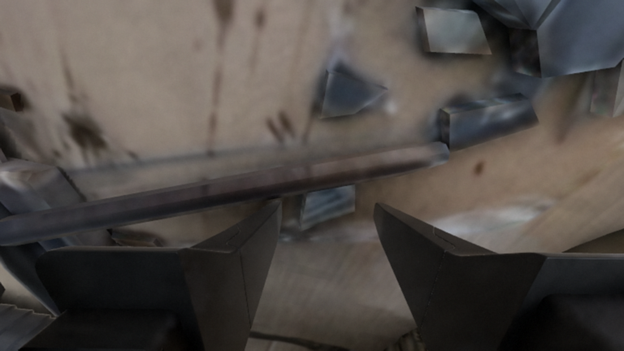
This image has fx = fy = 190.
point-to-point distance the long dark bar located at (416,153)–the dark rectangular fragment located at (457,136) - 2.4 cm
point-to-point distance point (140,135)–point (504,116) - 18.4 cm
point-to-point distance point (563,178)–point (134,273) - 19.6 cm
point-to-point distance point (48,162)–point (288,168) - 14.2 cm
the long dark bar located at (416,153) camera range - 9.1 cm
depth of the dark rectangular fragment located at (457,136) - 9.4 cm
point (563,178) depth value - 11.1 cm
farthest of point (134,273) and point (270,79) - point (270,79)
